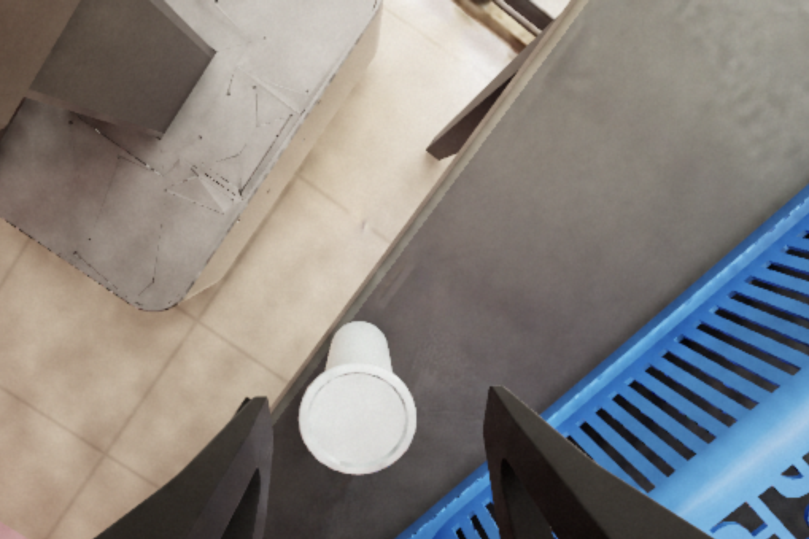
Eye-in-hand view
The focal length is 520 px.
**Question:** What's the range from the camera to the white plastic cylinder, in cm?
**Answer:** 13.7

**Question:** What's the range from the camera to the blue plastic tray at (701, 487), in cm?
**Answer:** 14.8

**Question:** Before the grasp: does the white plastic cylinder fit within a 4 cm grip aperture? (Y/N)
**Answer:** Y

